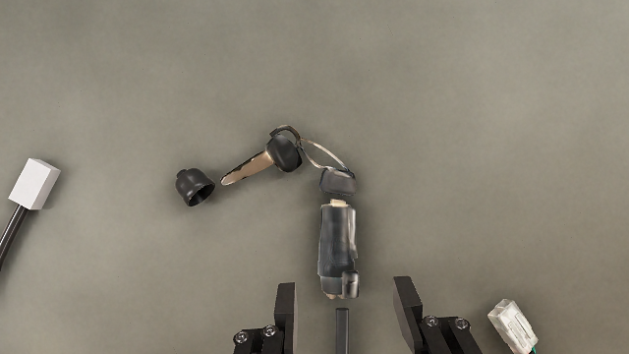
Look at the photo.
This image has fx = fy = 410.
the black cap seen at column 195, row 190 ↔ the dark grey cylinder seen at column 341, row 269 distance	0.089 m
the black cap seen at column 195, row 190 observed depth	0.221 m
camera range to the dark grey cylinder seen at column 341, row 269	0.215 m
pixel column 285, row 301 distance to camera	0.167 m
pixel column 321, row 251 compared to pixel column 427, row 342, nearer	Pixel column 427, row 342
